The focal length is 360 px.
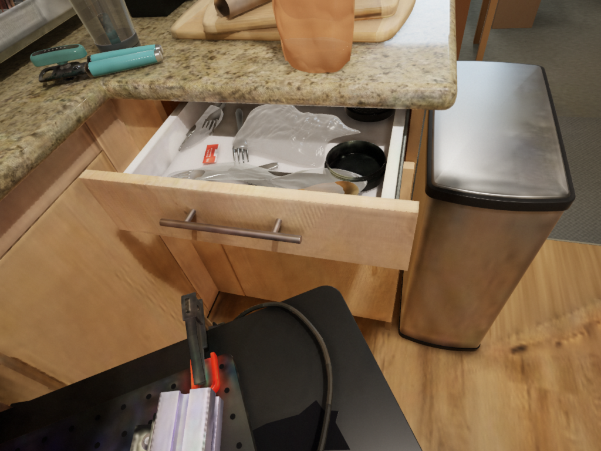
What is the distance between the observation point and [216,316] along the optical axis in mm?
1255

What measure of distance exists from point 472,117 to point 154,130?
0.65m

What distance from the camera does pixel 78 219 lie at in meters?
0.64

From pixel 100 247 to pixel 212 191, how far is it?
0.37m

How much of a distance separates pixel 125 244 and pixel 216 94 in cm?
39.1

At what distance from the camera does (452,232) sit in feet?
2.32

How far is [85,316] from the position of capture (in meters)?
0.68

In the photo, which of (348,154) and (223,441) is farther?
(348,154)

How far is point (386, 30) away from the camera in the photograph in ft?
1.88

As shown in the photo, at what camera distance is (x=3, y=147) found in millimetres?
511

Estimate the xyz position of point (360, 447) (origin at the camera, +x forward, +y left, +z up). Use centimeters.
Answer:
(32.3, -5.3, -19.8)

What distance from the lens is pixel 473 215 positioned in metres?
0.66

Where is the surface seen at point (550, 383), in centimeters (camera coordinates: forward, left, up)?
(99.6, -68.9, -43.4)

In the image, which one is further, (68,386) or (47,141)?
(47,141)

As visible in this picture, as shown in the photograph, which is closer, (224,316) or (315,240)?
(315,240)

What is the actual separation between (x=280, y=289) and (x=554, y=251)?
0.97 meters

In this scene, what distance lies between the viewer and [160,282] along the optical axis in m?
0.89
